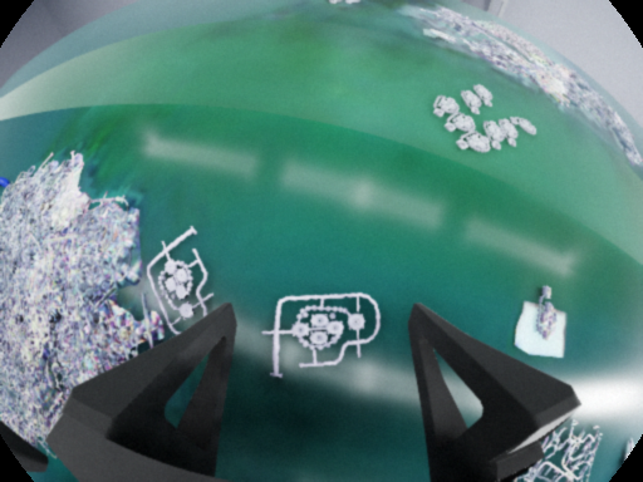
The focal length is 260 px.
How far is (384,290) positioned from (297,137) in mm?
112

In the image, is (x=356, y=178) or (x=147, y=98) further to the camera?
(x=147, y=98)

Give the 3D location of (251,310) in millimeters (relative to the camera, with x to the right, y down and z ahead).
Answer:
(-35, 35, 122)

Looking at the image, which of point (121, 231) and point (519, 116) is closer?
point (121, 231)

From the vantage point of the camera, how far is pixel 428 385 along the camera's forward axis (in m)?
0.08

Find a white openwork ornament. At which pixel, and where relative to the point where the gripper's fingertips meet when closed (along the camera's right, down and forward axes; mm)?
[495,128], offset (150, -129, 65)

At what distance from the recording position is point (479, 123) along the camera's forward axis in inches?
6.97

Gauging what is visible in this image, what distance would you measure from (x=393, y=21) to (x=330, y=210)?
0.32 metres

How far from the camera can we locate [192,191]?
147 millimetres

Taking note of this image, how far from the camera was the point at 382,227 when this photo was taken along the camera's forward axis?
13.9 centimetres

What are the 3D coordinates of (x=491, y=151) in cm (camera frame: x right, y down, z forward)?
(13.5, -7.1, 16.5)

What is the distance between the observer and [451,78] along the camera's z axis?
0.662 feet

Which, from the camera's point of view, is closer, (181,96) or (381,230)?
(381,230)

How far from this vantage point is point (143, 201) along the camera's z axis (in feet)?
0.48

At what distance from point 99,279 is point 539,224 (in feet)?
0.98

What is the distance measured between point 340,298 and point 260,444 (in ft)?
0.28

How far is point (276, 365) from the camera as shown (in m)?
0.11

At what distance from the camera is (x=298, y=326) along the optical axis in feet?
0.38
